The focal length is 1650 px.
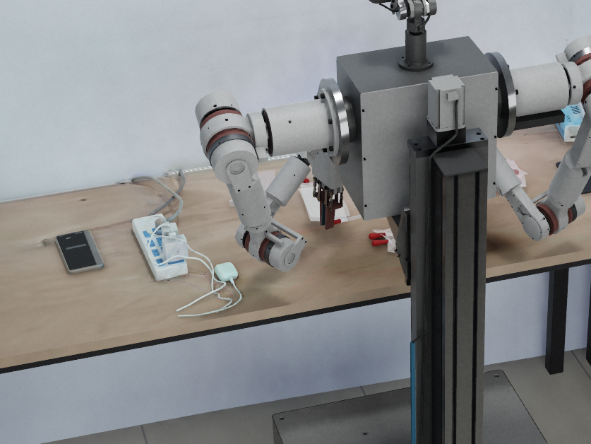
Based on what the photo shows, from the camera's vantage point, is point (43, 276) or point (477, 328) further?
point (43, 276)

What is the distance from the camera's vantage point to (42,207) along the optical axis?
3896 millimetres

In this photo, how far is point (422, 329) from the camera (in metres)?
3.181

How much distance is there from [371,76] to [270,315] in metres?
0.663

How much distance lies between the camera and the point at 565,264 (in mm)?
3710

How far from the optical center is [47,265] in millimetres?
3682

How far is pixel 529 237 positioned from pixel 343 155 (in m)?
0.759

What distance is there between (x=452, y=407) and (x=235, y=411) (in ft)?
4.267

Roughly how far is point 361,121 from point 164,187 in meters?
0.936

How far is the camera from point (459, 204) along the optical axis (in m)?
2.955

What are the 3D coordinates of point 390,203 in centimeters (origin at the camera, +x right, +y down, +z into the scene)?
(18.3, -3.6, 316.5)

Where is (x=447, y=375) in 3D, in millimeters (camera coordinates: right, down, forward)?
(290, 292, 3148)

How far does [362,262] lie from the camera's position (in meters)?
3.636

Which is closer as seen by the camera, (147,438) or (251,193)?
(251,193)

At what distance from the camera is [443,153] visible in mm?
2982

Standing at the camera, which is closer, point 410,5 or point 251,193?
point 410,5

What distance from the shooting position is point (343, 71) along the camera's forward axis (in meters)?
3.126
